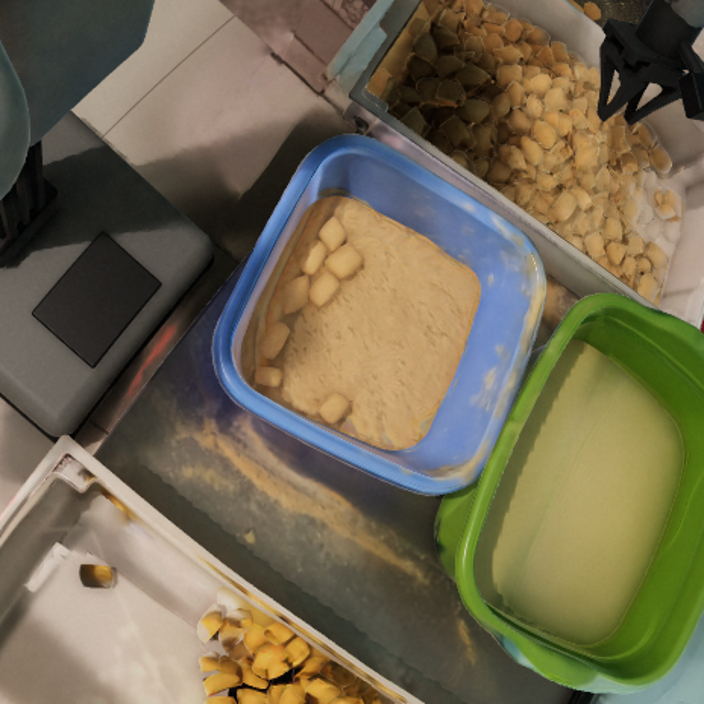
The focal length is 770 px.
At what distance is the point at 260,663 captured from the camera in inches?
26.48

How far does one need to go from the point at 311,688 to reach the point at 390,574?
152 mm

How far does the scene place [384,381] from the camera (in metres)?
0.771

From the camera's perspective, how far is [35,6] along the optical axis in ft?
1.370

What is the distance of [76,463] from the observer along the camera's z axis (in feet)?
1.978

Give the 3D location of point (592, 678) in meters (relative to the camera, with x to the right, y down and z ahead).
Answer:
(0.217, 0.315, 0.662)

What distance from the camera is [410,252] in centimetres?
78.6

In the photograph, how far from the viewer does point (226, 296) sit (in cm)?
75.1

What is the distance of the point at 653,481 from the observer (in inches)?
32.99

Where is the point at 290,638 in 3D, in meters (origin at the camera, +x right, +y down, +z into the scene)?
(-0.065, 0.266, 0.691)

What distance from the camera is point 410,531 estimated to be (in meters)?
0.782

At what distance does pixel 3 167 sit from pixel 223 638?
514 millimetres

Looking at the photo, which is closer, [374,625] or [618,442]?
[374,625]

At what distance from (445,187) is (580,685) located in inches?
19.41

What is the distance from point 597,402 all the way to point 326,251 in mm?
341

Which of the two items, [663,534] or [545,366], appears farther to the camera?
[663,534]

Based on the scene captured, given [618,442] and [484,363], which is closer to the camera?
[484,363]
